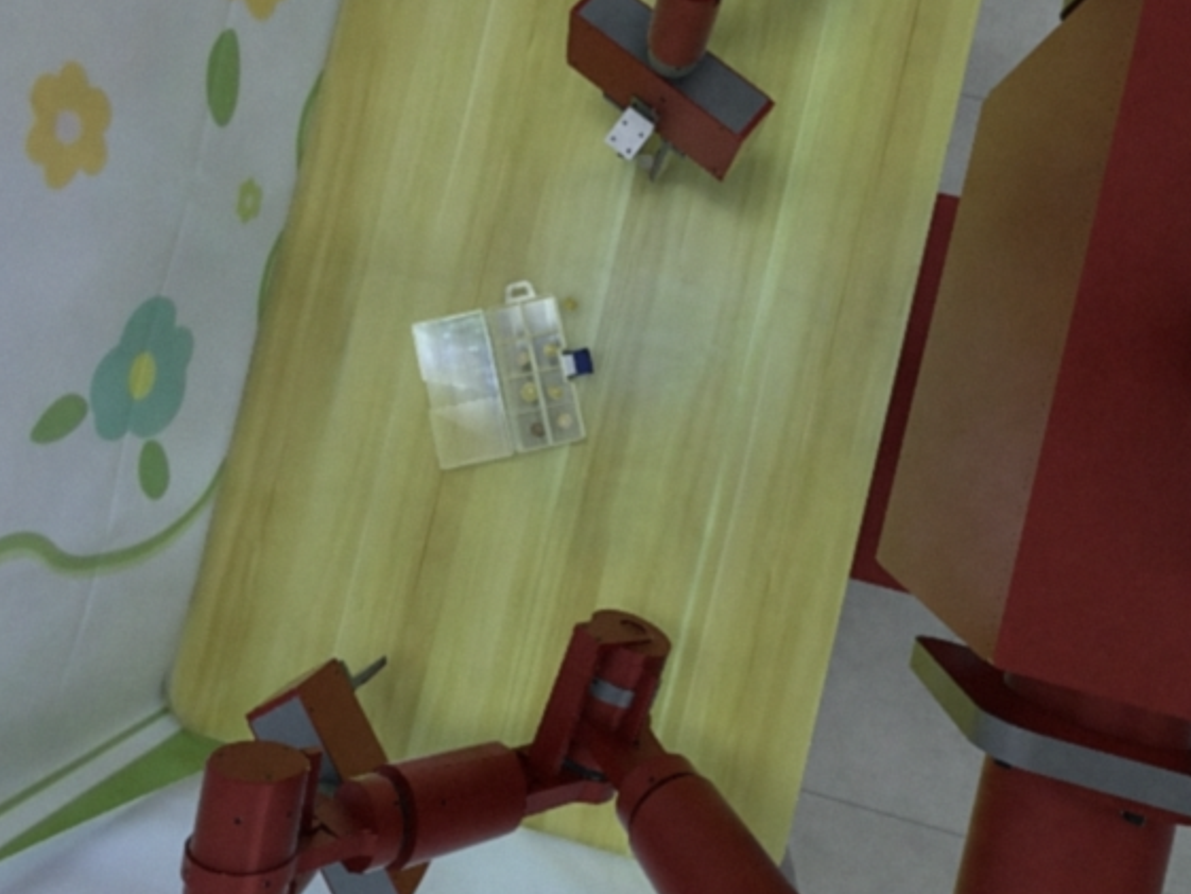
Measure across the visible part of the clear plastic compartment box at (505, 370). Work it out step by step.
True size ≈ 15.5 cm
Opposite edges: (427, 388), (589, 352)
Apparent size = √((589 − 427)² + (388 − 352)²) = 166 px
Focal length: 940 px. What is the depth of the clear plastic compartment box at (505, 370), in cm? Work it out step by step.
Distance = focal length × true size ÷ apparent size = 940 × 15.5 ÷ 166 = 87.8 cm
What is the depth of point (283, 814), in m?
0.490
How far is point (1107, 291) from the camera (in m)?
0.370
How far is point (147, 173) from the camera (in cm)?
69.8
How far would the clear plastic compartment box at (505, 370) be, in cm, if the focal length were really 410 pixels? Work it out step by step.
Distance = focal length × true size ÷ apparent size = 410 × 15.5 ÷ 166 = 38.3 cm
